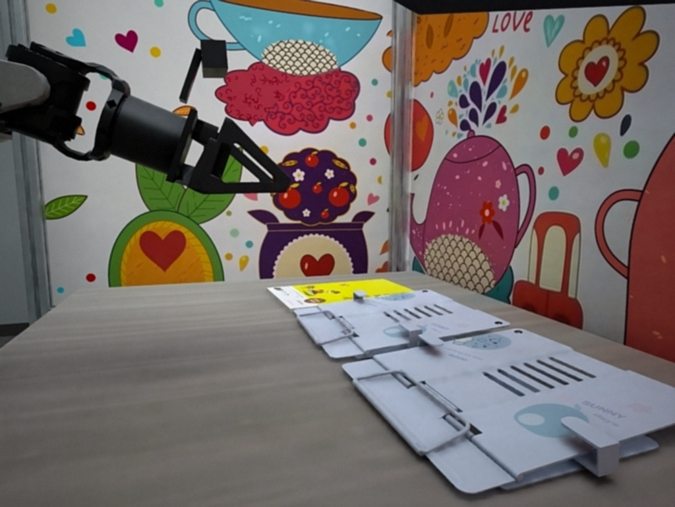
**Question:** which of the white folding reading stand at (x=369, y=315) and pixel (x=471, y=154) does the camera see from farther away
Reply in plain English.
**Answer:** Pixel (x=471, y=154) is more distant.

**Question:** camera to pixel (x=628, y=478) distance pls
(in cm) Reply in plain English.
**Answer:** Around 27 centimeters.

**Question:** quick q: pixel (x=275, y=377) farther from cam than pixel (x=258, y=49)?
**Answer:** no

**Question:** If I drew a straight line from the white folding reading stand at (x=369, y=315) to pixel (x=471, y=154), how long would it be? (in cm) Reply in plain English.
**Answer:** They're about 39 centimeters apart.

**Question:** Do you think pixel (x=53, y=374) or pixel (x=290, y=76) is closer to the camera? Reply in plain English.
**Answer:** It's pixel (x=53, y=374).

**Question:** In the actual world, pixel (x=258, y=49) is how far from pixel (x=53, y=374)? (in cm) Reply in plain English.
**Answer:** Approximately 76 centimeters.

